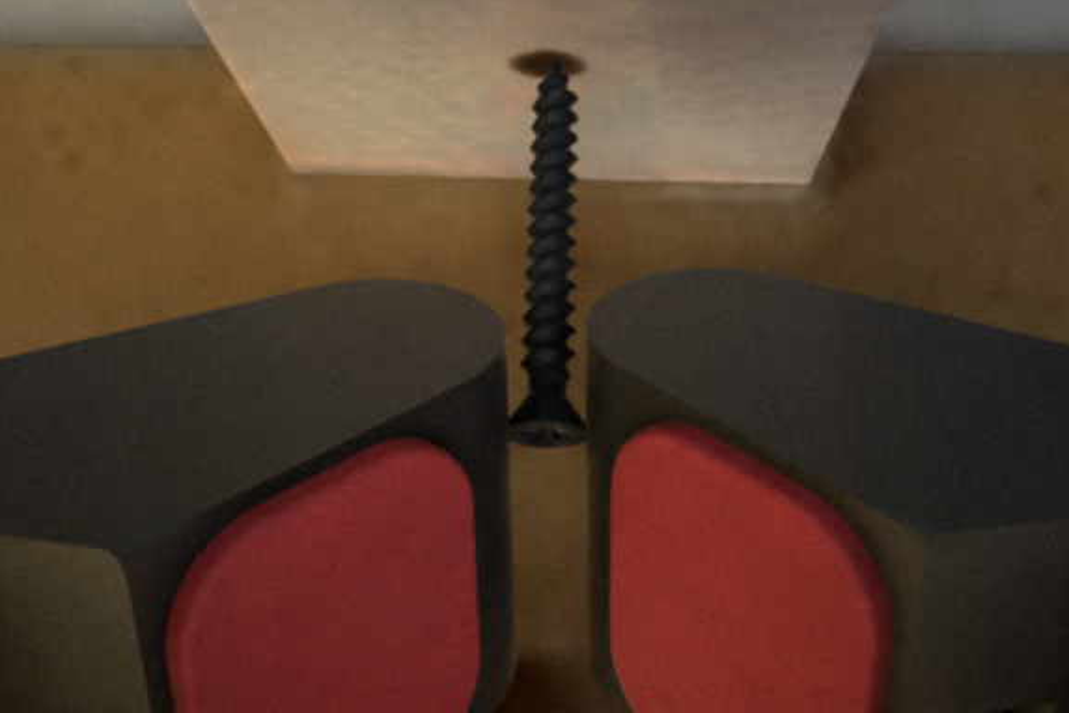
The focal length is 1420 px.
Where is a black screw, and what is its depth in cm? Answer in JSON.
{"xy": [547, 398], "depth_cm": 13.5}
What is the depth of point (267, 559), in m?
0.106
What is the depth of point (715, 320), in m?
0.131
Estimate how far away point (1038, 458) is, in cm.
10.9
